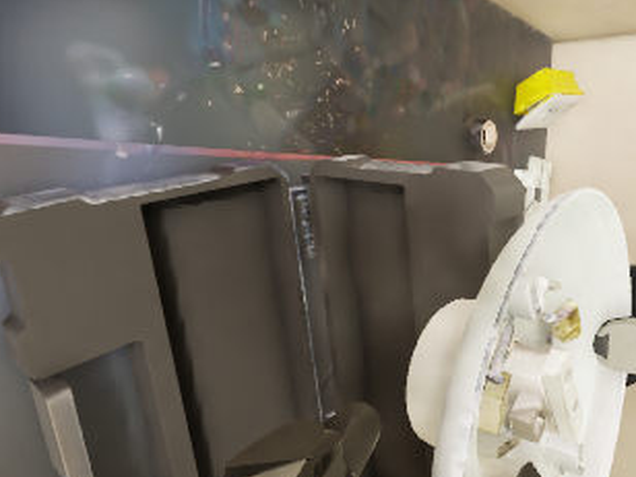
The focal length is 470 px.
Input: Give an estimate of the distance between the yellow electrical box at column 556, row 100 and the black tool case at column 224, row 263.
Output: 20.2 inches
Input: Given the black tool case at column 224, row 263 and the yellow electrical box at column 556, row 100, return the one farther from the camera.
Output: the yellow electrical box
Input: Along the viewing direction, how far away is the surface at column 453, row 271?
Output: 10.5 inches
